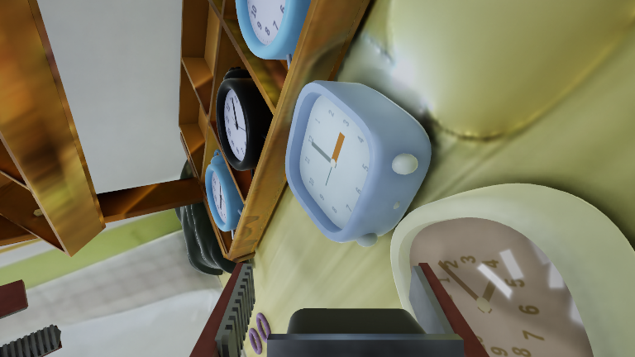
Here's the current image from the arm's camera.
- further back: the light blue square alarm clock @ (366,167) or the purple ring @ (260,327): The purple ring
- true distance the light blue square alarm clock @ (366,167) to the surface at (328,16): 0.091 m
- the surface at (584,312) z-depth: 0.098 m
- depth at the surface at (615,232): 0.106 m
- camera-nearest of the surface at (90,213) and the surface at (328,16): The surface at (328,16)
- nearest to cam (the surface at (610,133)|the surface at (220,244)): The surface at (610,133)
- the purple ring @ (260,327) → the surface at (220,244) length: 0.149 m
